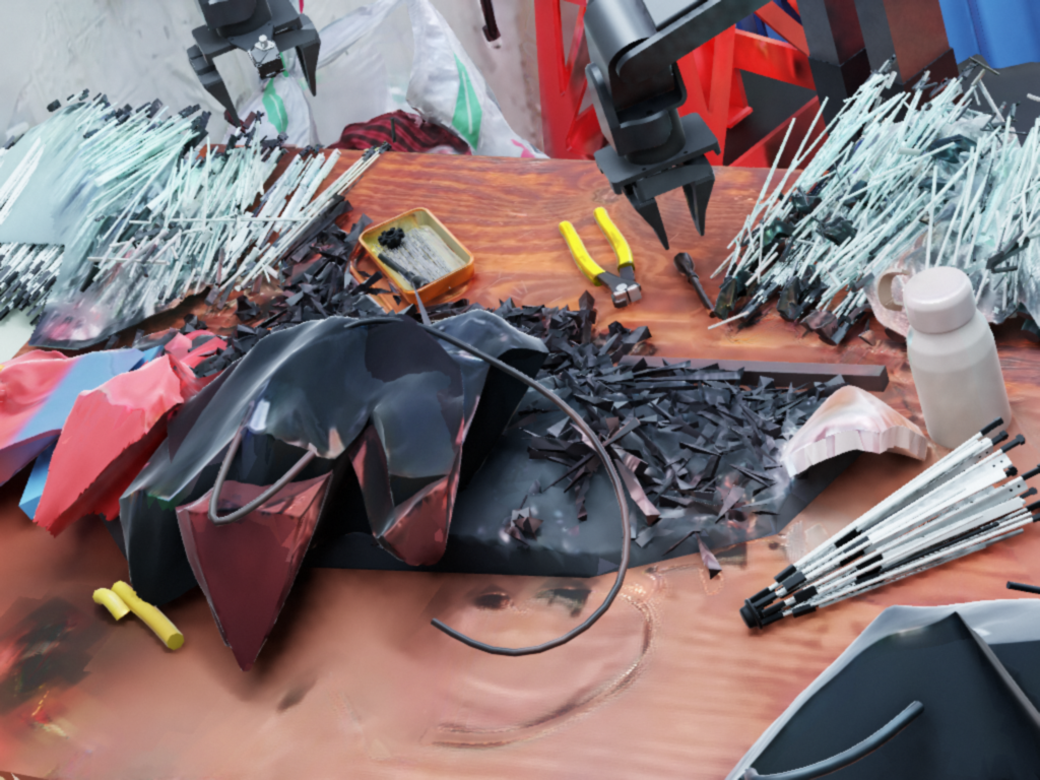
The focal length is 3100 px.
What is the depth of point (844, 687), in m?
2.24
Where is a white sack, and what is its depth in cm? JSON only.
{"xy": [439, 87], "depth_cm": 365.4}
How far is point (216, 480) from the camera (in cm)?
254.4
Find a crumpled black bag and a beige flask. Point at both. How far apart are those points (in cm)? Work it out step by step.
Crumpled black bag: at (329, 435), depth ≈ 257.9 cm
Beige flask: at (967, 343), depth ≈ 247.8 cm
Offset in the image plane ≈ 52.1 cm
Depth offset = 257.9 − 247.8 = 10.1 cm
Distance = √(offset in the image plane² + depth offset²) = √(52.1² + 10.1²) = 53.1 cm
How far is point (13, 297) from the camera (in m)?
3.20
